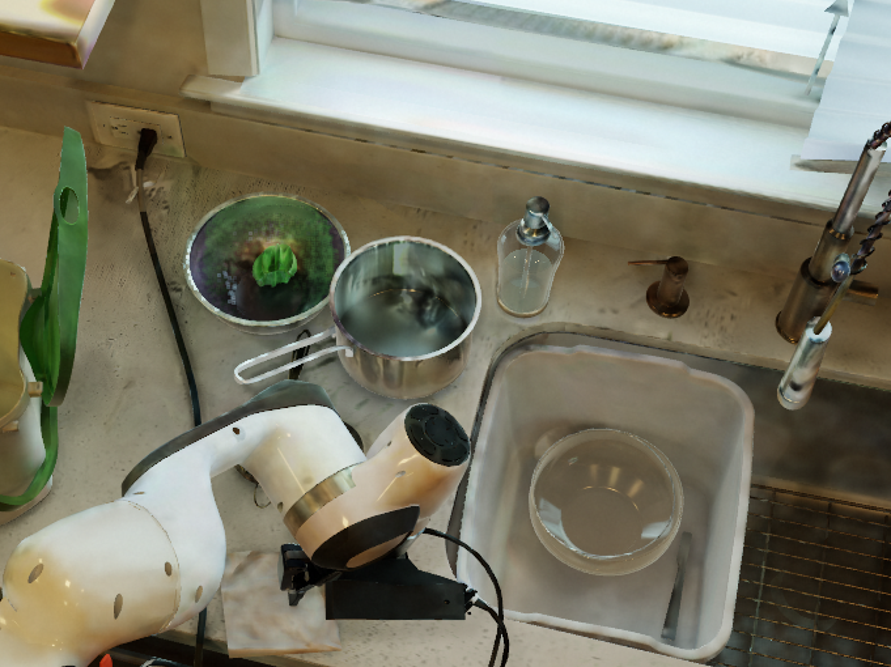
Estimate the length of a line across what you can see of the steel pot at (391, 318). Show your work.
Actual size: about 15.8 cm
Edge pixels: (354, 379), (366, 243)
Size in pixels = sqrt((366 - 354)^2 + (379 - 243)^2) = 137 px
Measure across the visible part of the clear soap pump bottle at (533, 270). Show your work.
Actual size: about 6.5 cm
Edge pixels: (498, 263), (553, 275)
Size in pixels = sqrt((553 - 498)^2 + (275 - 263)^2) = 56 px
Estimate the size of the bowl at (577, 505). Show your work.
Actual size: about 18.8 cm
Edge pixels: (531, 483), (680, 521)
Size in pixels = sqrt((680 - 531)^2 + (521 - 483)^2) = 154 px
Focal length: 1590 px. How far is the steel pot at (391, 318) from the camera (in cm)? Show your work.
Depth = focal length * actual size / size in pixels = 1590 * 15.8 / 137 = 183.4 cm
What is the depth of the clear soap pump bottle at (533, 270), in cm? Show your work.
Depth = focal length * actual size / size in pixels = 1590 * 6.5 / 56 = 184.6 cm
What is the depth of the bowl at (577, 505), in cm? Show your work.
Depth = focal length * actual size / size in pixels = 1590 * 18.8 / 154 = 194.1 cm
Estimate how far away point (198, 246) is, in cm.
192.0
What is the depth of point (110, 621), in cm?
118.9
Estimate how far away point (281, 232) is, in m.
1.965
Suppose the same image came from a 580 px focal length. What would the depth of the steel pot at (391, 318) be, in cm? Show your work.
Depth = focal length * actual size / size in pixels = 580 * 15.8 / 137 = 66.9 cm
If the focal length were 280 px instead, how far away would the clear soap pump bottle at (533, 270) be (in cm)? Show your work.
Depth = focal length * actual size / size in pixels = 280 * 6.5 / 56 = 32.5 cm
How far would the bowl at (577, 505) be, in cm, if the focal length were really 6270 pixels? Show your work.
Depth = focal length * actual size / size in pixels = 6270 * 18.8 / 154 = 765.4 cm
